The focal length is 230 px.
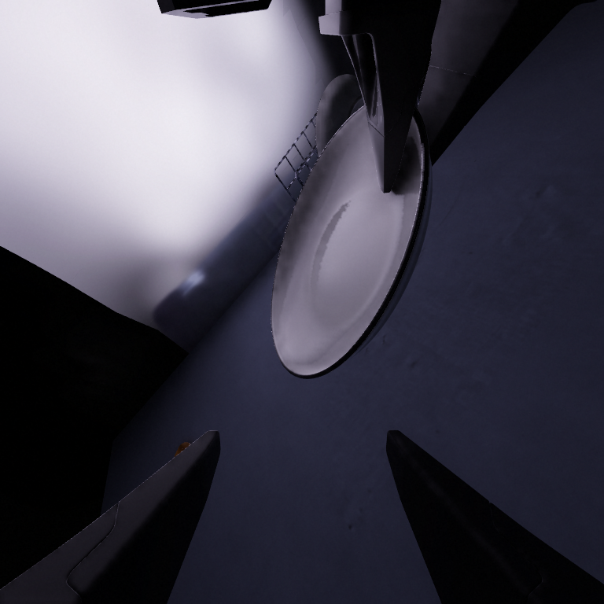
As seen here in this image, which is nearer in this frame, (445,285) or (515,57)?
(515,57)

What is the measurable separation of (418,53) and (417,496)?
14.2 centimetres

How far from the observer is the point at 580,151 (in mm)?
253

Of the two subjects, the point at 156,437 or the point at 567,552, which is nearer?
the point at 567,552

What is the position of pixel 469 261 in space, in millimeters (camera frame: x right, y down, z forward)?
(190, -46, 261)

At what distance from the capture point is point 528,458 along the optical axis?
162 mm

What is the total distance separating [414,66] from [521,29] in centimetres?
3.3

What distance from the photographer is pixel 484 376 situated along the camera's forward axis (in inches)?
7.89

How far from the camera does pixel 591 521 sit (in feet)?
0.446

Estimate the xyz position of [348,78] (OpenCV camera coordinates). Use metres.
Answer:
(0.067, -0.324, 0.334)

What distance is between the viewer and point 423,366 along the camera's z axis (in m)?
0.232

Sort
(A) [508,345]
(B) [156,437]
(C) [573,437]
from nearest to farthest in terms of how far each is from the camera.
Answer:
(C) [573,437] < (A) [508,345] < (B) [156,437]

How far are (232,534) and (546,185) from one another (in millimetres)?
521

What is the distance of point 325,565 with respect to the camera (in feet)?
0.645

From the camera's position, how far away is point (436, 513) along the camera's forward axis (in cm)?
6.1

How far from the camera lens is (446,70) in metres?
0.099

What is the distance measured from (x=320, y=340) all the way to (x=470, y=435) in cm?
14.7
